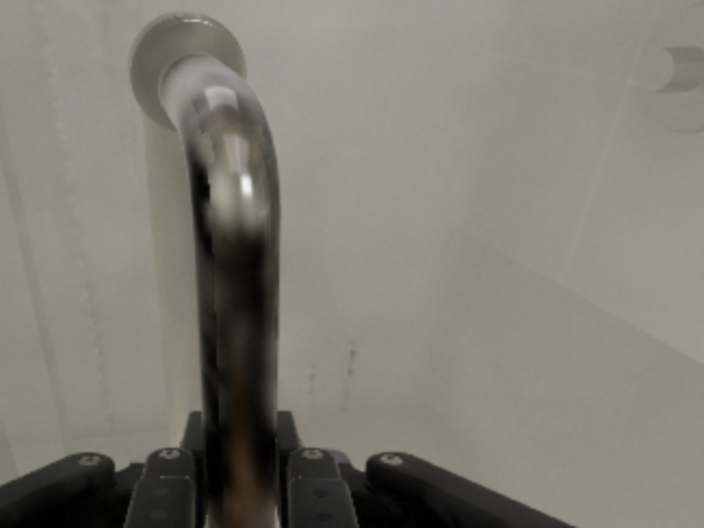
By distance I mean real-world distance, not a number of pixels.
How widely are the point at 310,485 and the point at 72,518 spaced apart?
0.183 ft

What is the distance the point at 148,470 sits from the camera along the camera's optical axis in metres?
0.116

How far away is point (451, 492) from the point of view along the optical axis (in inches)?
4.65

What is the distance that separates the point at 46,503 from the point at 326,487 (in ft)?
0.187

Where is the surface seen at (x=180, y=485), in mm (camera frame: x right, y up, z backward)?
(-35, -43, -101)

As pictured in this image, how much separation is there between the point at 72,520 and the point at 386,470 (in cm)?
7.1

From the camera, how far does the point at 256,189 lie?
11.0 cm

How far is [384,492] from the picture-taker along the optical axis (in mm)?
127

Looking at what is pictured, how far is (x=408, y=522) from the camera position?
0.422 ft

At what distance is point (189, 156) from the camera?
11.0 cm

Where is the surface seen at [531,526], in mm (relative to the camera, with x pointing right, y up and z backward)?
(29, -46, -107)

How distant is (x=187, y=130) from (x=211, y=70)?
0.059 feet

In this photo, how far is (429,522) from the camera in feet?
0.437

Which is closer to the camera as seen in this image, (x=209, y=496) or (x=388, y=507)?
(x=388, y=507)

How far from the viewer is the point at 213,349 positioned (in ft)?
0.413

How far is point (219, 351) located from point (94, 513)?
1.76 inches

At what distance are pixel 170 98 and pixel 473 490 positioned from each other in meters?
0.111

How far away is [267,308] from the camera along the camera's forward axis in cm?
12.5

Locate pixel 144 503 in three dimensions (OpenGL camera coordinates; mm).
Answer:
(-39, -43, -93)
